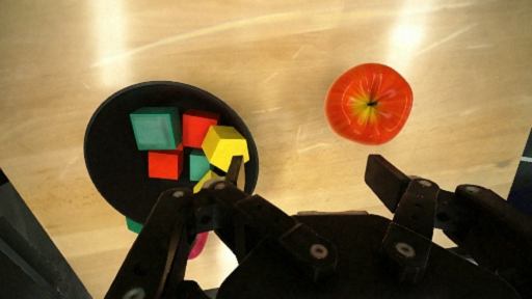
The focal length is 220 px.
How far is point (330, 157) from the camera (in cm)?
30.3
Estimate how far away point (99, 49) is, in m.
0.23
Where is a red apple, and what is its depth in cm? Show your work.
Position in the image: (353, 113)
Edge pixels: (349, 141), (387, 66)
Apparent size = √((387 - 349)² + (141 - 66)²) = 84 px
Physical size ≈ 7.3 cm
Depth = focal length × physical size / apparent size = 220 × 7.3 / 84 = 19.1 cm
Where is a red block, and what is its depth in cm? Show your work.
Position in the image: (193, 129)
Edge pixels: (197, 147), (202, 111)
Apparent size = √((202 - 197)² + (147 - 111)²) = 36 px
Physical size ≈ 4.1 cm
Depth = focal length × physical size / apparent size = 220 × 4.1 / 36 = 25.1 cm
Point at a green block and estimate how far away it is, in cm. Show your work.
Position in the image: (153, 136)
Edge pixels: (155, 107), (157, 149)
Apparent size = √((157 - 155)² + (149 - 107)²) = 42 px
Physical size ≈ 4.4 cm
Depth = focal length × physical size / apparent size = 220 × 4.4 / 42 = 23.0 cm
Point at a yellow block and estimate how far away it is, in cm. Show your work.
Position in the image: (222, 141)
Edge pixels: (206, 155), (243, 136)
Apparent size = √((243 - 206)² + (155 - 136)²) = 42 px
Physical size ≈ 4.2 cm
Depth = focal length × physical size / apparent size = 220 × 4.2 / 42 = 22.0 cm
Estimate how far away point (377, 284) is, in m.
0.06
